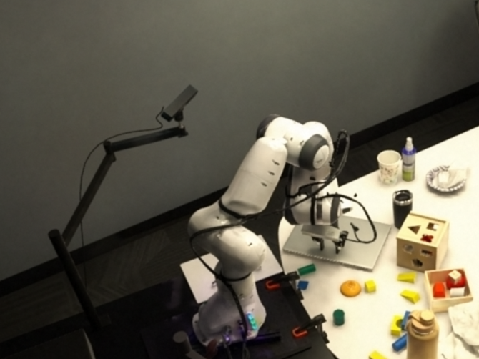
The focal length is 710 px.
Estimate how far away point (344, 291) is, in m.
2.42
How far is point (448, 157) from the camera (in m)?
2.87
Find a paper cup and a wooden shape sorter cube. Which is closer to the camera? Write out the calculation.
Paper cup: at (387, 165), depth ≈ 271.7 cm
Wooden shape sorter cube: at (418, 224), depth ≈ 243.9 cm
Compare the depths: 243.9 < 271.7
Closer to the camera: wooden shape sorter cube
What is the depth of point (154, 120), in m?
3.42
